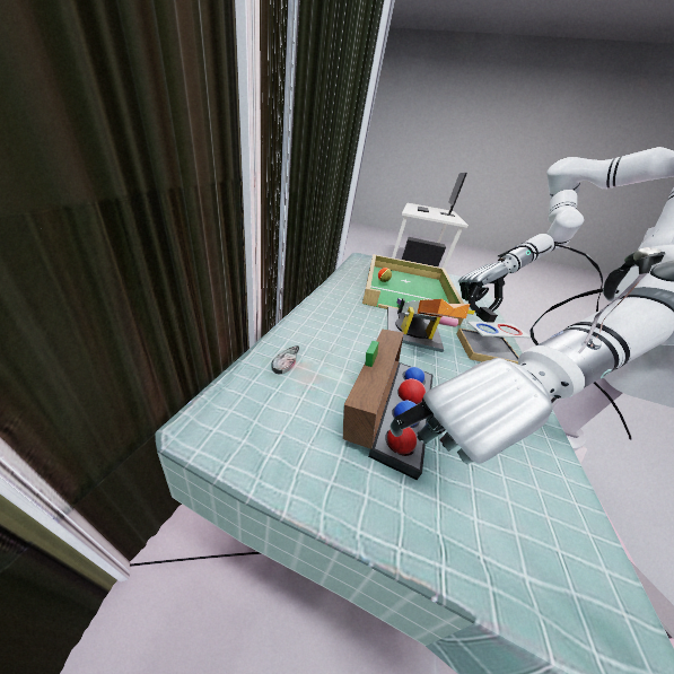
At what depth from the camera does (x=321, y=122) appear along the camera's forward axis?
1.136m

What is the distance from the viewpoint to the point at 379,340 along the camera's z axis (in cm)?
48.7

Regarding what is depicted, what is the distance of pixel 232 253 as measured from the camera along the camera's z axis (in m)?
0.688

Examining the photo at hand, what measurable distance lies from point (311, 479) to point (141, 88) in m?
0.644

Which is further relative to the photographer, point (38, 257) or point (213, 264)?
point (213, 264)

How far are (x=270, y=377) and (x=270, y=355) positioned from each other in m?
0.068

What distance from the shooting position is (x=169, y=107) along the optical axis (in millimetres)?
438

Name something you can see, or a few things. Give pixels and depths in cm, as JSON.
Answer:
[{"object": "white rectangular plate", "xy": [488, 318], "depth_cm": 68.5}, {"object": "case", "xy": [378, 400], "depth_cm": 34.7}]

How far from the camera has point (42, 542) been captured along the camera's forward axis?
0.427 metres

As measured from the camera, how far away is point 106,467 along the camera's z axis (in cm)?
51.9

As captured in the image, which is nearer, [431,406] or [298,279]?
[431,406]

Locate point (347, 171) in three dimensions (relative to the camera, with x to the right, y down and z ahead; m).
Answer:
(0.032, -0.890, 1.439)

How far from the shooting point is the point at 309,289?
1612 mm

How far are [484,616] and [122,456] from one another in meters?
0.735

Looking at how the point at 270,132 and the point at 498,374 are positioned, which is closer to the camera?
the point at 498,374

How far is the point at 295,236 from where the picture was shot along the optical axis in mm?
1293

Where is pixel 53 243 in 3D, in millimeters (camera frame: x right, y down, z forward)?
(-418, -133, 340)

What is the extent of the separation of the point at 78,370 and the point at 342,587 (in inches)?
21.77
